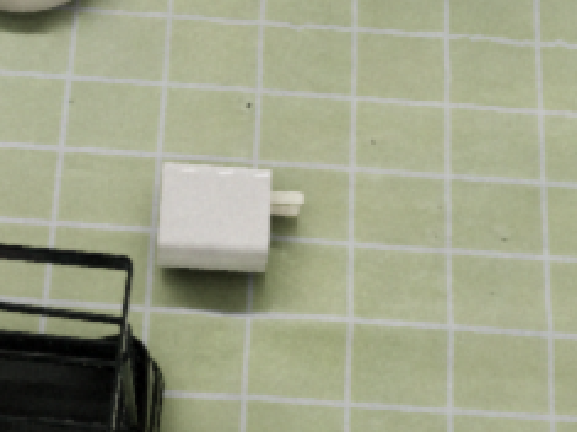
does the point at column 538, row 244 sit closer to the lens than the point at column 96, row 359 does
(yes/no) -> No.
What's the depth to the white block near column 207, row 204? Tell me briefly. -> The camera is 0.557 meters from the white block near column 207, row 204.
What's the spatial distance between the point at column 96, row 359 and the white block near column 207, row 204? Tell me briefly. -> It's about 0.090 meters.
What's the as-the-crow-flies distance from the point at column 553, row 150 to the point at column 433, row 285? Tell me briefly. -> I'd say 0.098 meters.
